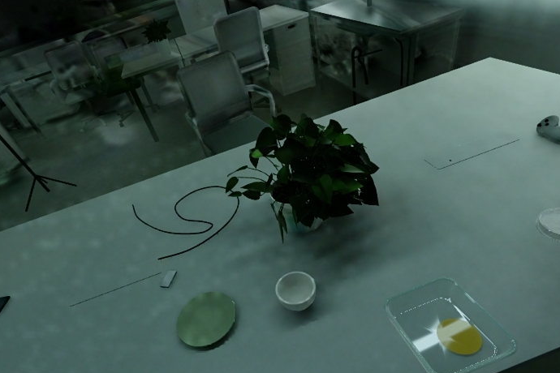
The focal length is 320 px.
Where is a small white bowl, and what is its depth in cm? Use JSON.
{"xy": [299, 284], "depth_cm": 82.1}
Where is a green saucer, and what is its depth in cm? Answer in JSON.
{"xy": [217, 306], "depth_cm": 85.8}
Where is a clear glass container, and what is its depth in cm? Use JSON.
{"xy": [432, 333], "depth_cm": 67.7}
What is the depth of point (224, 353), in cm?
75.9
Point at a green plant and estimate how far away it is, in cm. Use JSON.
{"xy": [323, 191], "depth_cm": 73.8}
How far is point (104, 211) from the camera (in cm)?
136.9
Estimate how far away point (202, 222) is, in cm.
115.0
